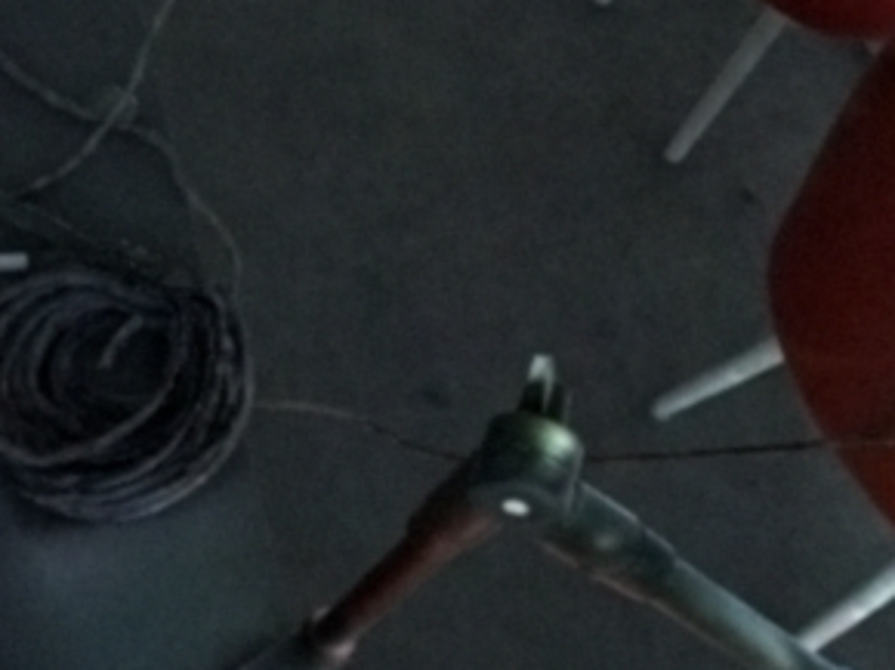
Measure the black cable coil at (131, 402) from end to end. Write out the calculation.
Actual size ≈ 15.4 cm
Edge pixels: (6, 277), (206, 478)
Size in the image = √((206 - 6)² + (478 - 277)²) = 284 px
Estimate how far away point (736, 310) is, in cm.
183.1
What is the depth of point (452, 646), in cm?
142.2
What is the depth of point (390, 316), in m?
1.670
